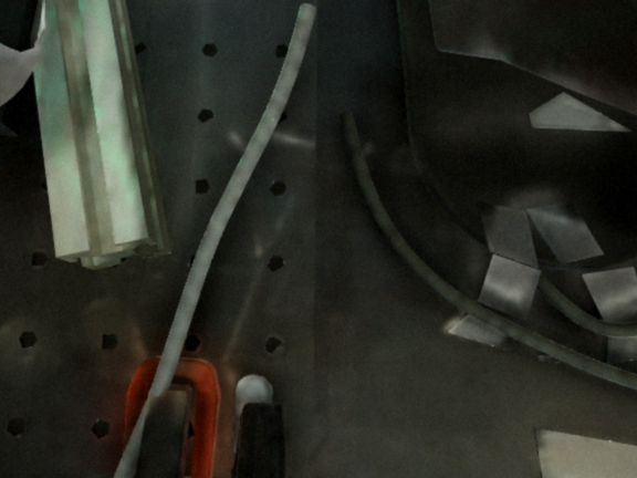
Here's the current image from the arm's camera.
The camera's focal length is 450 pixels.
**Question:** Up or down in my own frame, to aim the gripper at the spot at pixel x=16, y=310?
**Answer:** up

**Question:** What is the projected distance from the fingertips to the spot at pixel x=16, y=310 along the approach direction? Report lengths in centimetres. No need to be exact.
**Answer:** ~3 centimetres

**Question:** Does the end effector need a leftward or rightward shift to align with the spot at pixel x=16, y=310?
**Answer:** left

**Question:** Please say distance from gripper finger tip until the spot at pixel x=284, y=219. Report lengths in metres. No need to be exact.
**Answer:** ~0.06 metres

